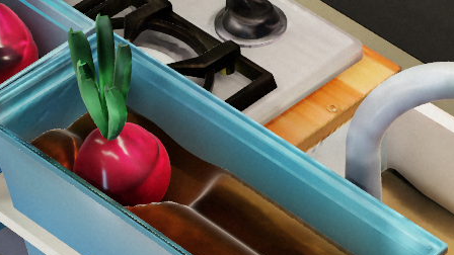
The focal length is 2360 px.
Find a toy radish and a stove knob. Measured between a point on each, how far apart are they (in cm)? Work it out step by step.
Toy radish: at (121, 146), depth ≈ 127.4 cm
Stove knob: at (263, 22), depth ≈ 156.7 cm
Difference in the image plane ≈ 11.6 cm
Depth difference = 156.7 - 127.4 = 29.3 cm
Distance = √(difference in the image plane² + depth difference²) = √(11.6² + 29.3²) = 31.5 cm
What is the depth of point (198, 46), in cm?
154.6
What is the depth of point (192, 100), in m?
1.308
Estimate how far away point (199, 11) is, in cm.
159.5
